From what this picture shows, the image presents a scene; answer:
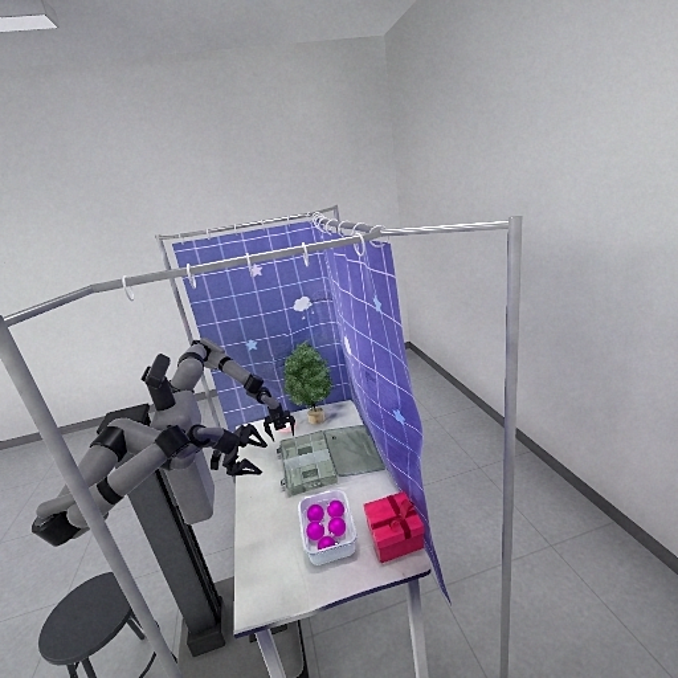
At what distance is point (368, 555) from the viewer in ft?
3.77

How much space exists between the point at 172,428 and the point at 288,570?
1.900 feet

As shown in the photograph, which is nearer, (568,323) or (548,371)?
(568,323)

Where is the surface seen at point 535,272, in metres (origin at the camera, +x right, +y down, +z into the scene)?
(1.074, -0.365, 2.111)

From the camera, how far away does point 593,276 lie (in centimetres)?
175.8

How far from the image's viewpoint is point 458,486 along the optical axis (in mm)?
2319

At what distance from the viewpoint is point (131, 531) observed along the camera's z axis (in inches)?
93.22

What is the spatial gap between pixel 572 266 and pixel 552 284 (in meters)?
0.16

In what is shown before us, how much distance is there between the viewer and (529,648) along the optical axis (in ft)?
4.96

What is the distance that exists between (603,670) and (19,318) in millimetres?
2076

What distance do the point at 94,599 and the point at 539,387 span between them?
2379 mm

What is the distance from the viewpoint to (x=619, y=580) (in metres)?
1.70

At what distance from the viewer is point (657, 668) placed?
1400mm

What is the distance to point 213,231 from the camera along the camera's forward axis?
5.093 ft

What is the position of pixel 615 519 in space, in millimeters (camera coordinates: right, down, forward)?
(1395, 913, 1952)

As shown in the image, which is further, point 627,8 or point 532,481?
point 532,481

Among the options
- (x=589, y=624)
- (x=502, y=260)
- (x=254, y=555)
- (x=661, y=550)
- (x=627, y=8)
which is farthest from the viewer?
(x=502, y=260)
